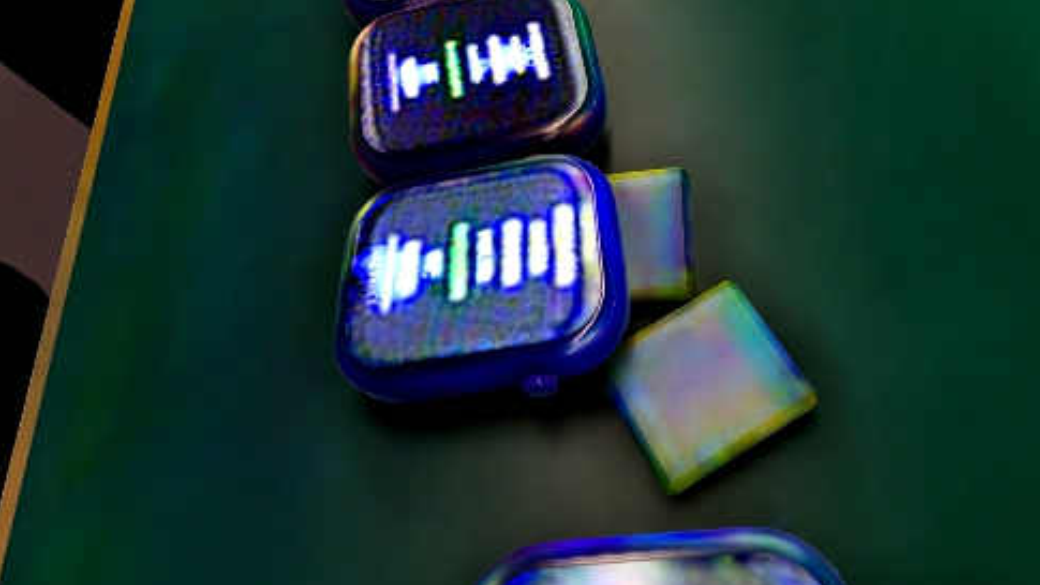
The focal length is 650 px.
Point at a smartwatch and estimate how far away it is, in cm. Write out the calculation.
Position in the image: (464, 99)
Opposite edges: (349, 102), (600, 62)
Span in pixels = √((600 - 349)² + (102 - 62)²) = 254 px
Real span ≈ 4.9 cm
Distance = focal length × real span / span in pixels = 650 × 4.9 / 254 = 12.5 cm
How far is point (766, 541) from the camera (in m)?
0.083
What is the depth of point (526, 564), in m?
0.082
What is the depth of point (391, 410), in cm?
11.7
